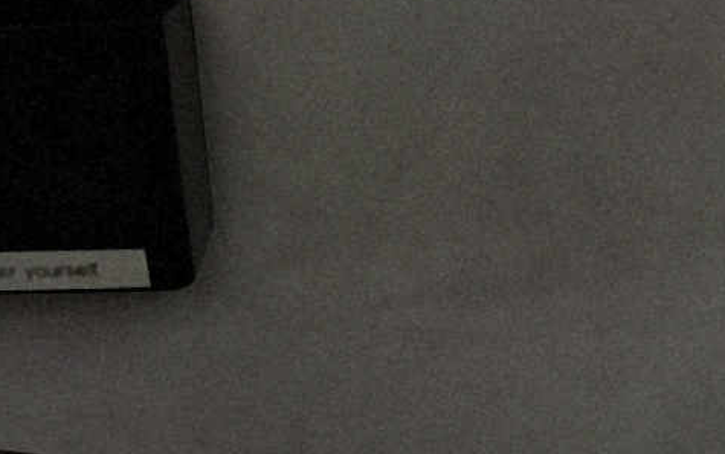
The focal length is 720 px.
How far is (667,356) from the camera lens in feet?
0.852

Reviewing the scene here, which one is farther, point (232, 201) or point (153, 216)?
point (232, 201)

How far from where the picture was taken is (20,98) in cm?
16.7

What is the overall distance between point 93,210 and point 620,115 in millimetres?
153

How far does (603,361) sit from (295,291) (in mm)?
111

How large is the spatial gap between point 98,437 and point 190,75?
0.152 m

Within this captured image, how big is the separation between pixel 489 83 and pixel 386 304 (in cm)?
8.2

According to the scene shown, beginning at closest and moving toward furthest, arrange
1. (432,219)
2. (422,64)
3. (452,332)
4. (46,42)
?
1. (46,42)
2. (422,64)
3. (432,219)
4. (452,332)

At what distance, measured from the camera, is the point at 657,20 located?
20.5cm

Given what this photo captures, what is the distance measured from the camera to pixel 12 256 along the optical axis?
0.613 ft

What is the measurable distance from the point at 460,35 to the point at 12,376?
7.70 inches

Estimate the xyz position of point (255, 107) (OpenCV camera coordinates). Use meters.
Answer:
(-0.032, -0.036, 0.212)

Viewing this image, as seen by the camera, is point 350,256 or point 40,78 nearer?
point 40,78

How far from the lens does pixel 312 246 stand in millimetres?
235

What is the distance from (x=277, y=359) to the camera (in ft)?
0.837

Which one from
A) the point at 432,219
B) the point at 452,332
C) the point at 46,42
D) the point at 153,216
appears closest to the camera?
the point at 46,42

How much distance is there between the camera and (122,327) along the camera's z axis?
0.810 ft

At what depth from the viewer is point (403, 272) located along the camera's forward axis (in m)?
0.240

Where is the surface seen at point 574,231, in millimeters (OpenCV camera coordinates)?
(68, 1, 235)

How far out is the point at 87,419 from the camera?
26.5 cm

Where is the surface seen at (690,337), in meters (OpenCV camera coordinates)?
(0.112, 0.037, 0.256)

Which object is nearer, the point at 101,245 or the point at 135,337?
the point at 101,245

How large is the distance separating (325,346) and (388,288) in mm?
32
